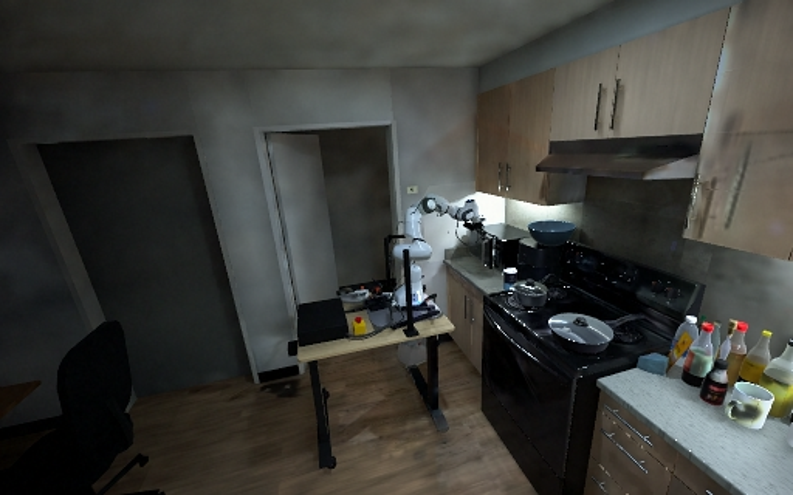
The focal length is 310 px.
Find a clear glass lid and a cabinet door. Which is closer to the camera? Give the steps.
Clear glass lid: at (522, 285), depth ≈ 186.3 cm
Cabinet door: at (662, 81), depth ≈ 122.1 cm
Comparison: 122.1 < 186.3
Closer to the camera: cabinet door
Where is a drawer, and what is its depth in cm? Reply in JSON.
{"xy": [607, 450], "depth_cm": 137.8}
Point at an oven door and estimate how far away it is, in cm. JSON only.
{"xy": [536, 389], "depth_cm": 159.0}
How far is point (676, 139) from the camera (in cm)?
120.4
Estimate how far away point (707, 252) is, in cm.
140.8
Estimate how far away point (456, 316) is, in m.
2.827
